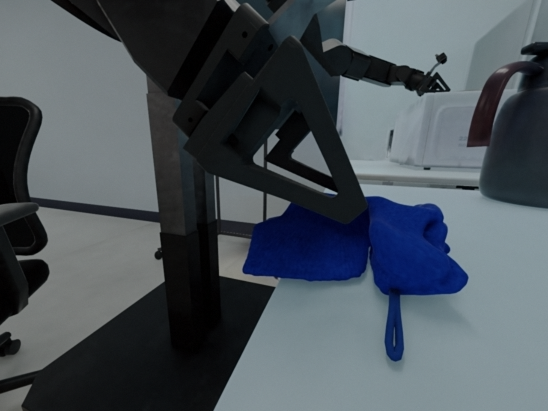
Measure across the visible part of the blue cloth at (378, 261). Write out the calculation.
Real size ≈ 10.3 cm
Edge pixels: (286, 208), (434, 294)
Size in pixels = √((434 − 286)² + (294 − 208)²) = 171 px
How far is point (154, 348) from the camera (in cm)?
63.7
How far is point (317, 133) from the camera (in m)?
0.096
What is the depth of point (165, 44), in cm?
11.9
